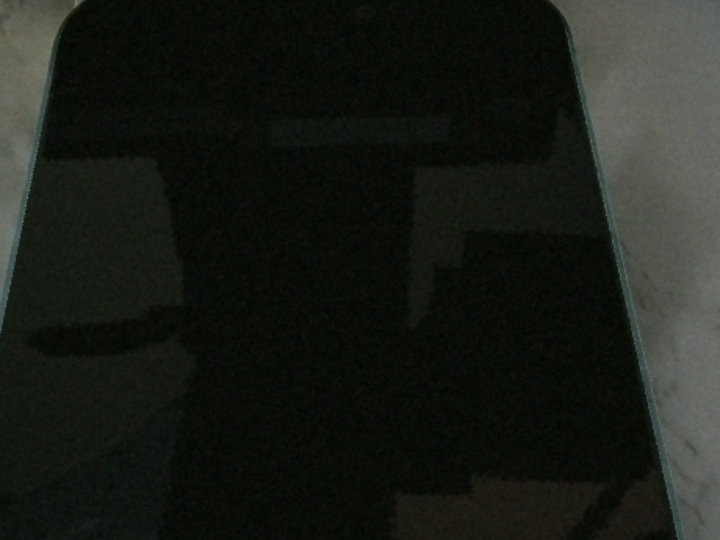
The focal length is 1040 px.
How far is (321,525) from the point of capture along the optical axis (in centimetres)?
10.0

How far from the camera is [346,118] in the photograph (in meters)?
0.133

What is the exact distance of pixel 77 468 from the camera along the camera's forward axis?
0.103m

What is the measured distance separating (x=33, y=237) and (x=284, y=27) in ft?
0.152

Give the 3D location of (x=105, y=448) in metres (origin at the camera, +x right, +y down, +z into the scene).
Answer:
(-0.026, 0.018, 0.105)

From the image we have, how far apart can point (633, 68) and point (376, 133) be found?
0.310 feet

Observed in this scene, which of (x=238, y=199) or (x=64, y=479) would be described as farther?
(x=238, y=199)

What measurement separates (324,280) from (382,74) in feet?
0.113

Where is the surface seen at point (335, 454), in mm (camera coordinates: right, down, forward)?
(-2, 19, 105)

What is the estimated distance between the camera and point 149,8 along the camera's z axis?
0.145 m

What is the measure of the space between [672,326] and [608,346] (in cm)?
6.5

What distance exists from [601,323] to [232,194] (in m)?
0.046

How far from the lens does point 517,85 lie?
0.137m

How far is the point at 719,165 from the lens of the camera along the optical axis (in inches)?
7.65

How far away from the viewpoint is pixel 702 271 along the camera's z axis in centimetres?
18.1

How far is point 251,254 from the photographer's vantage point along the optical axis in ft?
0.393

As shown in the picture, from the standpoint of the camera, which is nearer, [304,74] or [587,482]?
[587,482]

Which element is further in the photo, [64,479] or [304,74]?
[304,74]

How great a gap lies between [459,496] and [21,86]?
13.4 centimetres

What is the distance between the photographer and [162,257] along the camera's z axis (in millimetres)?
119

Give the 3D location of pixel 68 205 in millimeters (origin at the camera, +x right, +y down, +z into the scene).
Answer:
(-35, -8, 123)
